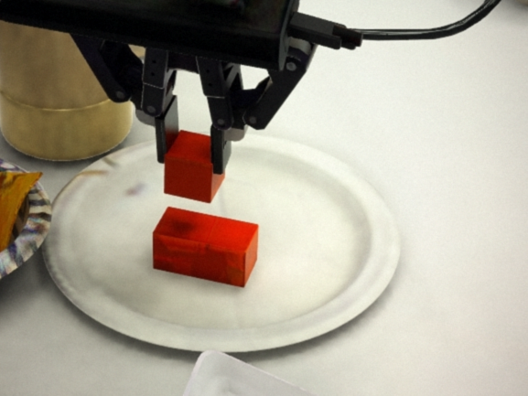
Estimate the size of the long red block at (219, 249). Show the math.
Physical size ~ 6.5 cm
Edges: (153, 236), (257, 257)
Size in the image = sqrt((257 - 153)**2 + (257 - 236)**2) = 106 px
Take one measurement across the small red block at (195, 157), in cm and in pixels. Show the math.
Physical size ~ 3.8 cm
Edges: (187, 198), (201, 134)
Size in the image = sqrt((201 - 187)**2 + (198 - 134)**2) = 66 px
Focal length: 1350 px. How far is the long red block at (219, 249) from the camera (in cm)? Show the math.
Distance from the camera = focal length * physical size / size in the image = 1350 * 6.5 / 106 = 82.8 cm
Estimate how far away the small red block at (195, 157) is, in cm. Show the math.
Distance from the camera = focal length * physical size / size in the image = 1350 * 3.8 / 66 = 77.7 cm
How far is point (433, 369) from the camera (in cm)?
75.9
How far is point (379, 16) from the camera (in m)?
1.099
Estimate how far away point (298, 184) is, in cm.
89.8
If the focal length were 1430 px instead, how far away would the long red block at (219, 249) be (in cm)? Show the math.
Distance from the camera = focal length * physical size / size in the image = 1430 * 6.5 / 106 = 87.7 cm
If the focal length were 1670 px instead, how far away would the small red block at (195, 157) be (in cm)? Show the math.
Distance from the camera = focal length * physical size / size in the image = 1670 * 3.8 / 66 = 96.2 cm
